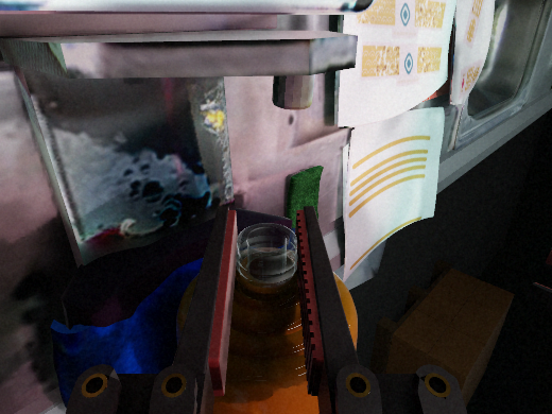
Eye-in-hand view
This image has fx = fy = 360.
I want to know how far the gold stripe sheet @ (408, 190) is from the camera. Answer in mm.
483

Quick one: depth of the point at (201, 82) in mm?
204

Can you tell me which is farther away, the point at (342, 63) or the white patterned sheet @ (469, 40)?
white patterned sheet @ (469, 40)

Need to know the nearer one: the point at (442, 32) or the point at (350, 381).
point at (350, 381)

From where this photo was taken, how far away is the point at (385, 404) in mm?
90

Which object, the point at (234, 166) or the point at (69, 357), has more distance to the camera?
point at (234, 166)

